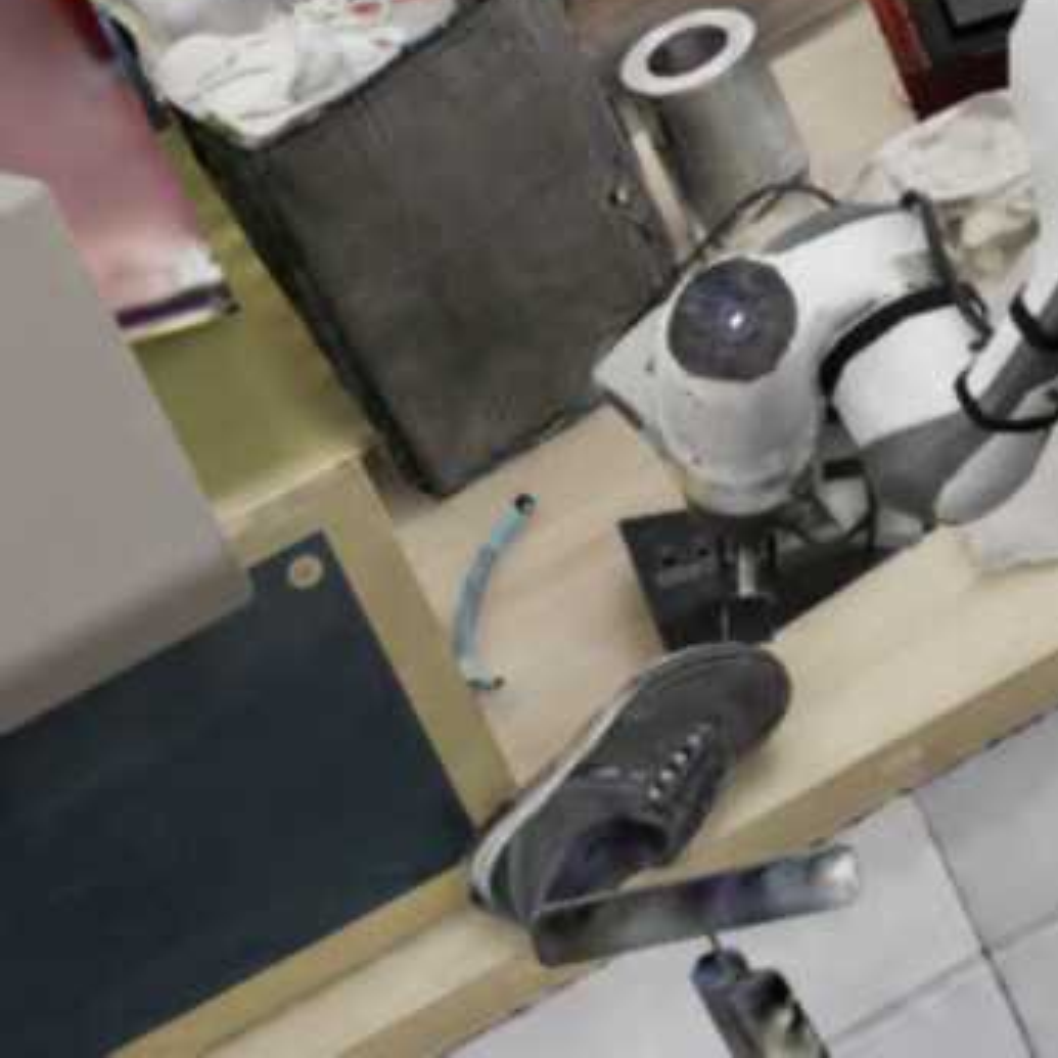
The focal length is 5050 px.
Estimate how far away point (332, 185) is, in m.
3.39
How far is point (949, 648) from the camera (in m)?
3.20
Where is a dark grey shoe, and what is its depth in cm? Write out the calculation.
Position in the image: (676, 737)
Opposite edges: (498, 919), (772, 653)
Span in pixels = √((772 - 498)² + (919 - 653)²) = 382 px
Physical span ≈ 23.8 cm
Depth = focal length × physical span / span in pixels = 5050 × 23.8 / 382 = 314.6 cm
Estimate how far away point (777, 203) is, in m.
3.61
